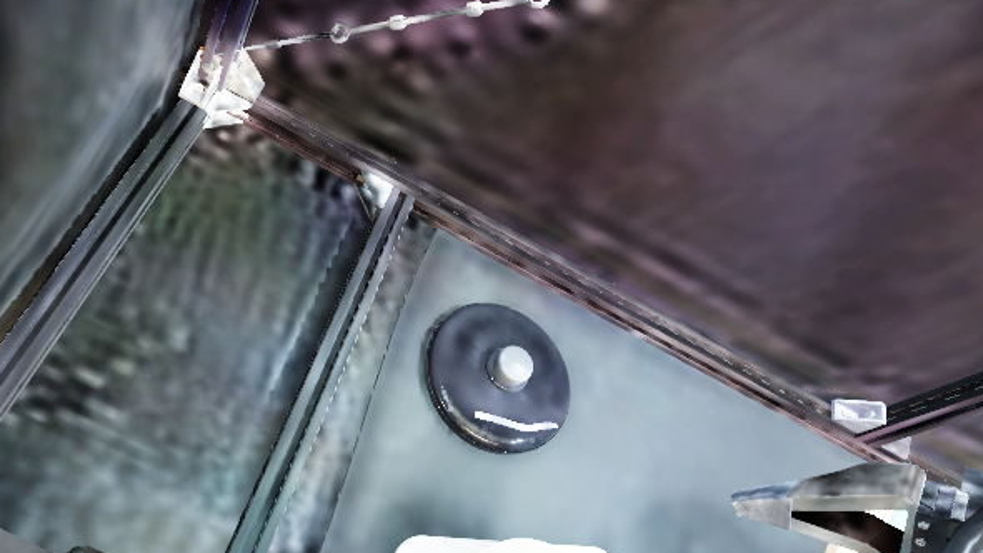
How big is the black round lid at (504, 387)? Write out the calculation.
Actual span ≈ 11.2 cm
Edge pixels: (439, 322), (553, 436)
Span in the image = √((553 - 439)² + (436 - 322)²) = 161 px
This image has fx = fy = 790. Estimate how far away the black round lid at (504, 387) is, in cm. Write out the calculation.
Distance from the camera = focal length × actual span / span in the image = 790 × 11.2 / 161 = 55.0 cm
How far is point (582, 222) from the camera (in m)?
0.588
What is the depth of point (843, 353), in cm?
61.0
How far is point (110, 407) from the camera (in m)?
0.462
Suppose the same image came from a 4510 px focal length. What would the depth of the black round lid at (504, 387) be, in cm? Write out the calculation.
Distance from the camera = focal length × actual span / span in the image = 4510 × 11.2 / 161 = 313.7 cm
